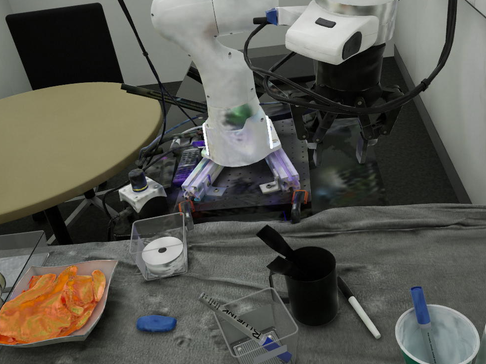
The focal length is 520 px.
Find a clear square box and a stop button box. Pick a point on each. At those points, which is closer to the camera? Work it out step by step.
Clear square box: at (146, 259), depth ≈ 93.7 cm
Stop button box: at (143, 201), depth ≈ 112.4 cm
Depths: 93.7 < 112.4
Answer: clear square box
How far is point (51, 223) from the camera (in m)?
1.804
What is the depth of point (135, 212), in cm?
113.8
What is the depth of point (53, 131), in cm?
166.3
